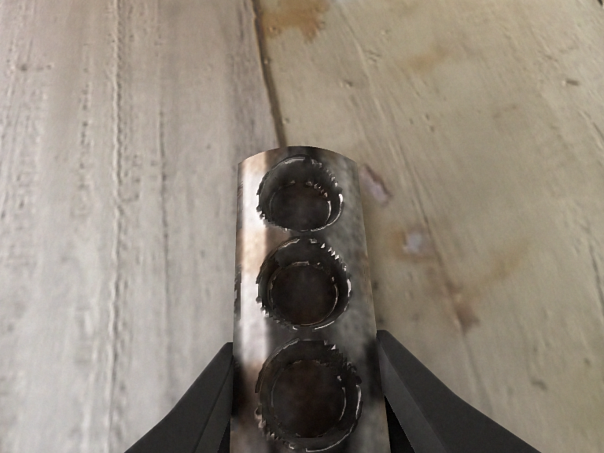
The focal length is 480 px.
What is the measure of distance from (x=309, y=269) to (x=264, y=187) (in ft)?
0.077

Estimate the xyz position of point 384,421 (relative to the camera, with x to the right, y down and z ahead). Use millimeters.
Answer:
(17, 40, 97)

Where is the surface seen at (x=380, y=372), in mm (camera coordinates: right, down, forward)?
(17, 31, 102)

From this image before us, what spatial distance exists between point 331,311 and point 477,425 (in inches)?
1.78

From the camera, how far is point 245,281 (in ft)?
0.357

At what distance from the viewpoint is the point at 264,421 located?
0.304ft

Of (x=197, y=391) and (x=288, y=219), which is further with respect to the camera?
(x=288, y=219)

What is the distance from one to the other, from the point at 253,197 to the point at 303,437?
56mm

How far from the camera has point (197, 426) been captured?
0.245ft

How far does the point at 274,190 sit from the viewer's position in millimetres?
123

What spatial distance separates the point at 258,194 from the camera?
0.386ft

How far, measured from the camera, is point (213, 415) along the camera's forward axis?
81 mm

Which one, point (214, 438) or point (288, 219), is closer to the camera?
point (214, 438)

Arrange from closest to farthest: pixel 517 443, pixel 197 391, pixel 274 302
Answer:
pixel 517 443
pixel 197 391
pixel 274 302

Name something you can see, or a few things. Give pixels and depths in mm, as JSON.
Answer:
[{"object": "metal block", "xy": [314, 362], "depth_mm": 103}]

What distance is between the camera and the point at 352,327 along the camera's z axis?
0.336ft

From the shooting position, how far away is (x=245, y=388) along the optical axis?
9.7cm

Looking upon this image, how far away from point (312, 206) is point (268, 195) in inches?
0.45
